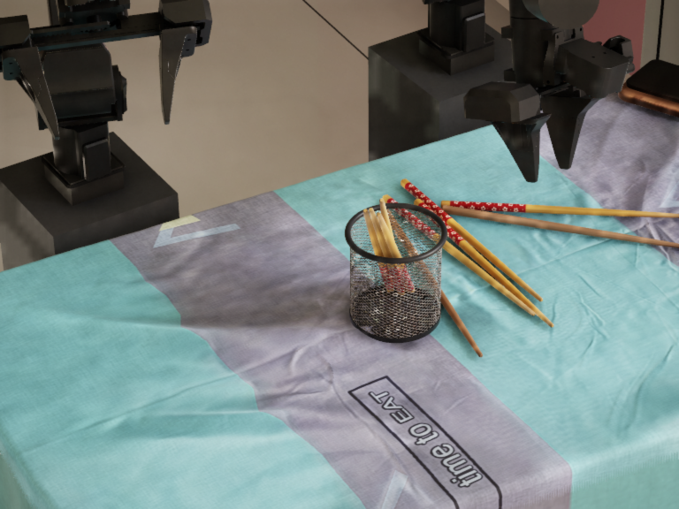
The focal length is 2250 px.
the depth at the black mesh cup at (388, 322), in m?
Approx. 2.05 metres.
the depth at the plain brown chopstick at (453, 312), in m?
Approx. 2.09 metres.
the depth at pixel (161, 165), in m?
Approx. 3.62 metres.
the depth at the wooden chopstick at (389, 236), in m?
Approx. 1.95 metres.
